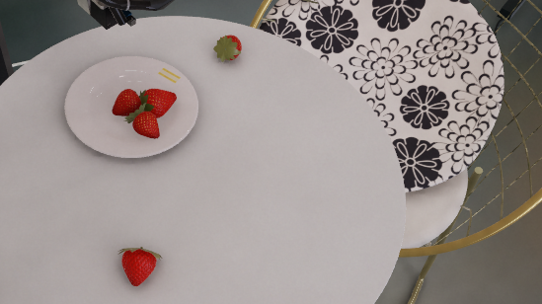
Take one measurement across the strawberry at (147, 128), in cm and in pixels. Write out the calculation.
Actual size ≈ 3.9 cm
Edge pixels: (134, 111), (155, 139)
Size in the image = √((155 − 134)² + (139 − 111)²) = 35 px
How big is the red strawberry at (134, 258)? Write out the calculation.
Actual size ≈ 3.6 cm
Edge pixels: (124, 248), (150, 274)
Size in the image = √((150 − 124)² + (274 − 248)²) = 37 px
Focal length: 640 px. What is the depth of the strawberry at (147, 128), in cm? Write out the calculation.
Distance = focal length × actual size ÷ size in the image = 640 × 3.9 ÷ 35 = 71.3 cm
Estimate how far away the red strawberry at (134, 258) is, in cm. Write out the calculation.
Distance = focal length × actual size ÷ size in the image = 640 × 3.6 ÷ 37 = 62.3 cm
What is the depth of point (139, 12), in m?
1.881
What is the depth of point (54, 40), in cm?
178.7
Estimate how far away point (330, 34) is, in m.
1.092
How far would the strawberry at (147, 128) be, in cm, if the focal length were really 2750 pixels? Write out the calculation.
Distance = focal length × actual size ÷ size in the image = 2750 × 3.9 ÷ 35 = 306.4 cm
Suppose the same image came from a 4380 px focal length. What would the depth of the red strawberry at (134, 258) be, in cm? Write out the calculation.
Distance = focal length × actual size ÷ size in the image = 4380 × 3.6 ÷ 37 = 426.2 cm
